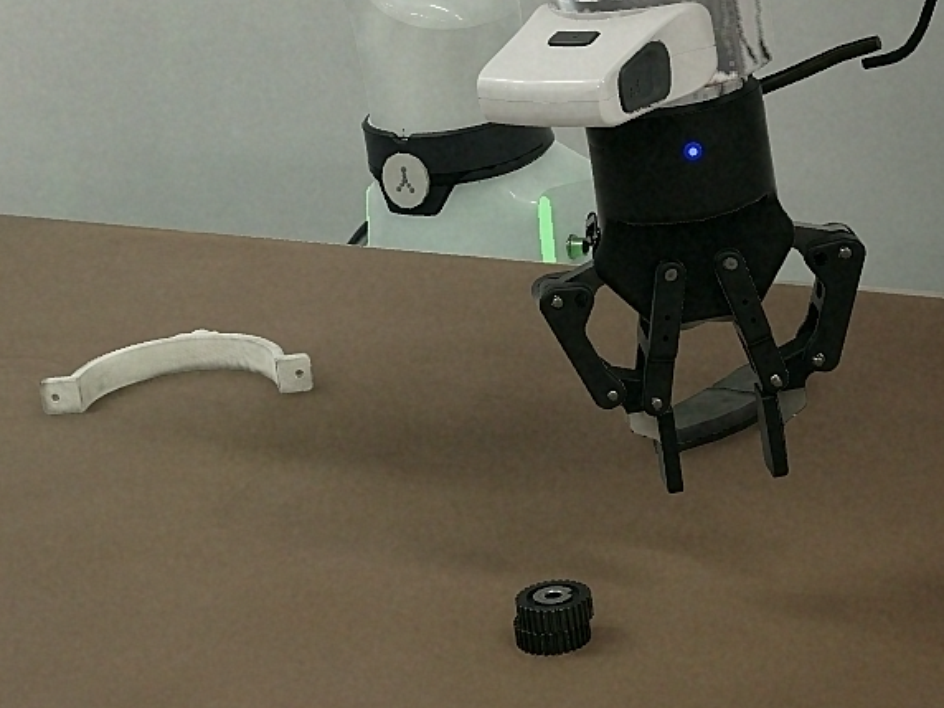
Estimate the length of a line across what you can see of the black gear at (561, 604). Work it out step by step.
Physical span ≈ 3.2 cm
Edges: (516, 611), (592, 600)
Span in the image = √((592 − 516)² + (611 − 600)²) = 77 px
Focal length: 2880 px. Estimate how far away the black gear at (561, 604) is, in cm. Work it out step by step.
Distance = focal length × physical span ÷ span in the image = 2880 × 3.2 ÷ 77 = 119.7 cm
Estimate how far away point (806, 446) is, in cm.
140.5
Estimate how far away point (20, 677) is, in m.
1.31
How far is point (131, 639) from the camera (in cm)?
132.5
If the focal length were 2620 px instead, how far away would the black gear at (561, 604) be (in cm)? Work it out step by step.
Distance = focal length × physical span ÷ span in the image = 2620 × 3.2 ÷ 77 = 108.9 cm
